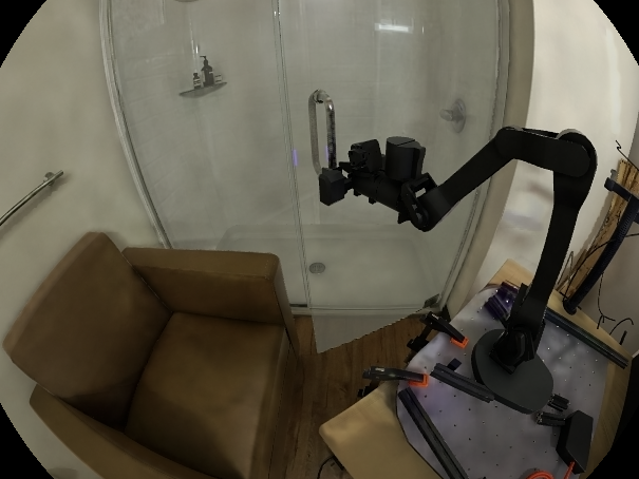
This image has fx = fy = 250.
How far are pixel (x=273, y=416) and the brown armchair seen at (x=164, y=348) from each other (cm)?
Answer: ~46.0 cm
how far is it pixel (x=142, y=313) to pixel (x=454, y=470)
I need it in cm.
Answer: ~100.2 cm
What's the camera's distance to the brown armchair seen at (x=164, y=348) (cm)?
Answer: ~73.2 cm
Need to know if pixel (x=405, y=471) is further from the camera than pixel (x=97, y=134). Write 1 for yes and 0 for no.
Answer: 0
